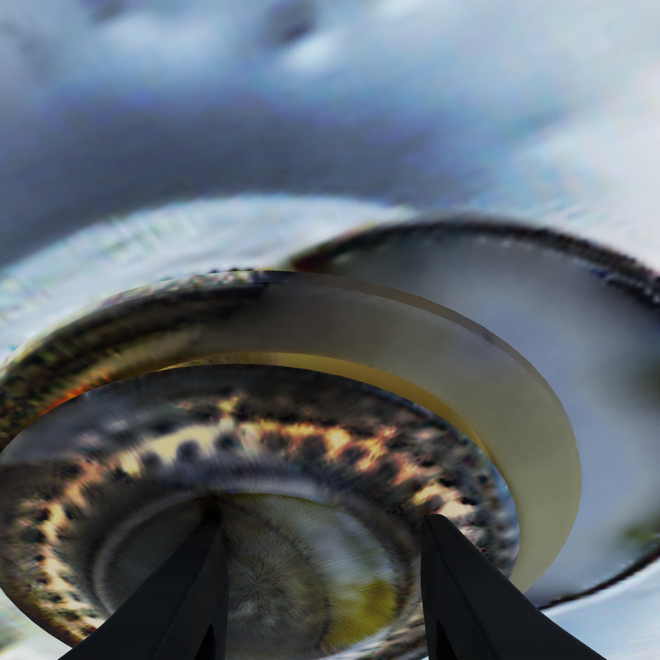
Operator: Estimate how far from the lens pixel (546, 279) is. (Unit: centimetres)
Robot: Looks like 9.2 cm.
Operator: Which is at less depth: pixel (77, 544) or pixel (223, 158)?
Robot: It looks like pixel (223, 158) is nearer.
Operator: Measure how far pixel (376, 348) and pixel (77, 544) are from each other. (Unit: centimetres)
Robot: I get 5.7 cm.
Operator: Which object, pixel (376, 348) or pixel (342, 567), has more distance to the camera?
Robot: Looks like pixel (342, 567).
Operator: what is distance of pixel (647, 223) to the camera
(Unit: centimetres)
Robot: 8.5 cm or so.
Operator: Depth estimate for pixel (514, 368), please. (Unit: centimetres)
Robot: The camera is 9.8 cm from pixel (514, 368).
